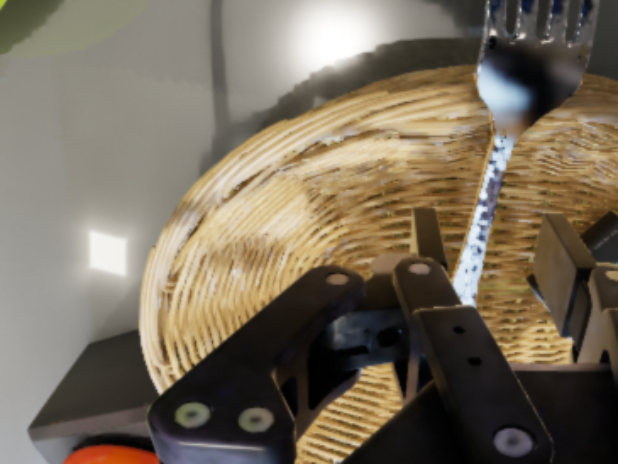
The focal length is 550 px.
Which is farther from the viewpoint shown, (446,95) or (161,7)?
(161,7)

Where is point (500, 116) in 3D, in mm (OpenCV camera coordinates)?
(44, -27, 121)

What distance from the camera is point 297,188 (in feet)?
0.54

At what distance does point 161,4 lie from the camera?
0.21 metres

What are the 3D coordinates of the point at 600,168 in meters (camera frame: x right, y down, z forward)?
(0.099, -0.022, 0.169)

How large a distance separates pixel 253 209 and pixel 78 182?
125 mm

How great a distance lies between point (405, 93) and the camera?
0.423ft

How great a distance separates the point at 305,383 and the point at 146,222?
0.17 m

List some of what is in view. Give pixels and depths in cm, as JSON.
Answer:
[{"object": "metal fork", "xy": [507, 87], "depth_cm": 11.2}]

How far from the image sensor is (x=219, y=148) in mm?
228

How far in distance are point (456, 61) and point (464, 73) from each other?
2.23 inches

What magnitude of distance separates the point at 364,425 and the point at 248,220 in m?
0.10

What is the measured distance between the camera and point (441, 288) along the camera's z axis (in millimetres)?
110

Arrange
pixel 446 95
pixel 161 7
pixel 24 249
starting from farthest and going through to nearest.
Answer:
1. pixel 24 249
2. pixel 161 7
3. pixel 446 95

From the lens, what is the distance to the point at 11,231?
10.33 inches

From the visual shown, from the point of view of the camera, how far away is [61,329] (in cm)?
28.4

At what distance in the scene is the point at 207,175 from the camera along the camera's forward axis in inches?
5.60
